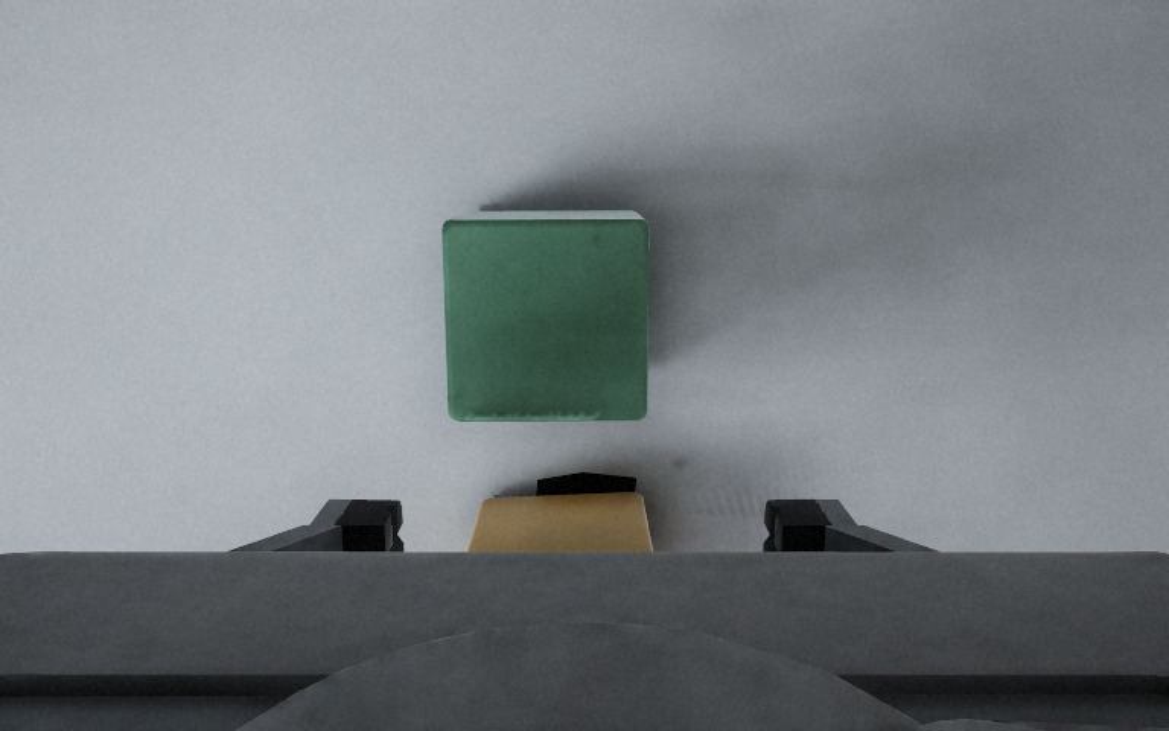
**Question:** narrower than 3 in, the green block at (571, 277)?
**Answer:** yep

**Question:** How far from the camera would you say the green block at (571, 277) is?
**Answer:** 216 mm

